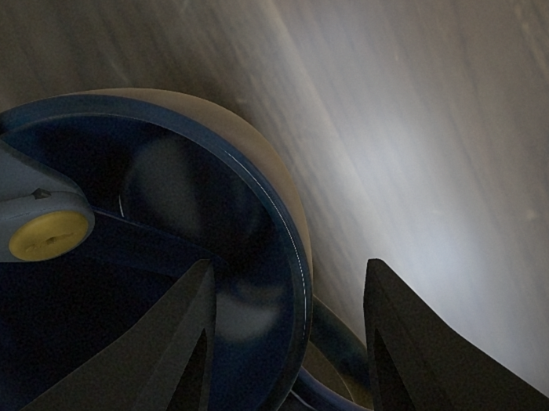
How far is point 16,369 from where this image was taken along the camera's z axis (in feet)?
0.424

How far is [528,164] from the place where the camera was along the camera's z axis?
7.90 inches

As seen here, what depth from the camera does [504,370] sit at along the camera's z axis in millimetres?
67

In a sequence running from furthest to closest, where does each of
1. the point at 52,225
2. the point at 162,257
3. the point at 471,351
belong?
the point at 162,257
the point at 52,225
the point at 471,351

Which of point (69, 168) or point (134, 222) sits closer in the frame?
point (134, 222)

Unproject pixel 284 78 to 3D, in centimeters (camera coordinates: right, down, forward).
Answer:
(0.4, -4.8, 19.5)

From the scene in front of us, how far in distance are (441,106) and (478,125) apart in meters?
0.016

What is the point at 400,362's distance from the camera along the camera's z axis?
0.083 m

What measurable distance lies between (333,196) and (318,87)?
43 mm

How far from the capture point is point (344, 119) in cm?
19.8

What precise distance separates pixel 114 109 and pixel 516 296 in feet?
0.603

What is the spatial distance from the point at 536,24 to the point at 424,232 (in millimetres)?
88

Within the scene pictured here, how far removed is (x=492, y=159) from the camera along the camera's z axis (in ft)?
0.658

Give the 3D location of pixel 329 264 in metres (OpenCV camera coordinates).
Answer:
(0.023, 0.024, 0.211)

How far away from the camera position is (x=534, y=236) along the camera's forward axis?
0.207 meters

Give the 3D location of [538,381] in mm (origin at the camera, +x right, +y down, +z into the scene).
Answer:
(114, 76, 222)

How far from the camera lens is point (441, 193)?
204 millimetres

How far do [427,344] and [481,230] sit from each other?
147 millimetres

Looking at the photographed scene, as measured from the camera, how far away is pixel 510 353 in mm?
219

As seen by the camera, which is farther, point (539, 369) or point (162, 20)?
point (539, 369)

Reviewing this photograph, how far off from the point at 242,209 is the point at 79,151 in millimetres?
63

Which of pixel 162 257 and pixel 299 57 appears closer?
pixel 162 257

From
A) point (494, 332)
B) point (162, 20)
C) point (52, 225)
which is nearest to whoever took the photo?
point (52, 225)
